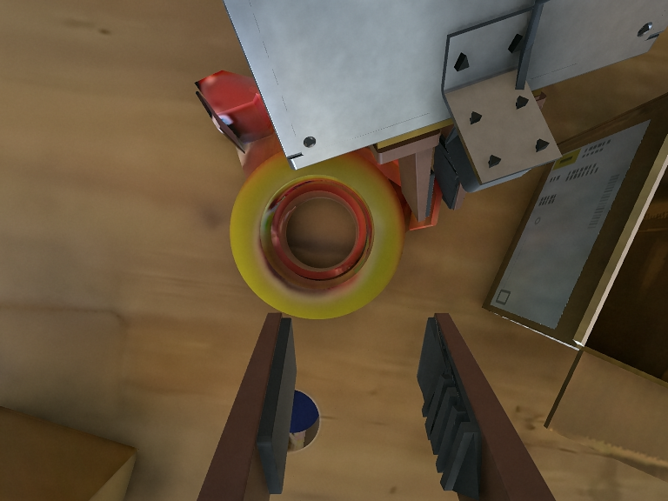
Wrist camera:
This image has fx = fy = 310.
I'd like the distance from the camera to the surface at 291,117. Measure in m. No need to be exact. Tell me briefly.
The surface at 291,117 has a depth from the camera of 0.10 m.
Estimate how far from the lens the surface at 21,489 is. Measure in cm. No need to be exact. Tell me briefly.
Looking through the camera, the surface at 21,489 is about 19 cm away.
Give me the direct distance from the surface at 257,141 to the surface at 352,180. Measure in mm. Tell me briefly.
The surface at 257,141 and the surface at 352,180 are 95 mm apart.
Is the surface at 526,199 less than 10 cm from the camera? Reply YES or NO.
NO
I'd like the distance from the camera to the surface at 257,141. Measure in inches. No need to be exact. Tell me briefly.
Measured from the camera, the surface at 257,141 is 10 in away.
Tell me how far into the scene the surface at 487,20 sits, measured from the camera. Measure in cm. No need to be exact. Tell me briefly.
The surface at 487,20 lies at roughly 9 cm from the camera.
